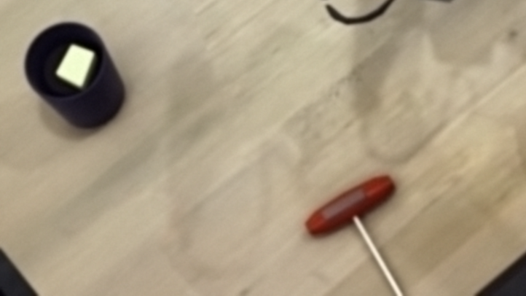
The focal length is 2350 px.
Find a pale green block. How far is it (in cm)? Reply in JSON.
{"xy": [75, 68], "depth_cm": 203.1}
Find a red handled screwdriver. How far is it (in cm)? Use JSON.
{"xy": [327, 217], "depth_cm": 201.2}
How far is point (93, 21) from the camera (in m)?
2.14
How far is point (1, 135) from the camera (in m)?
2.11
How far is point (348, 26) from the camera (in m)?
2.10
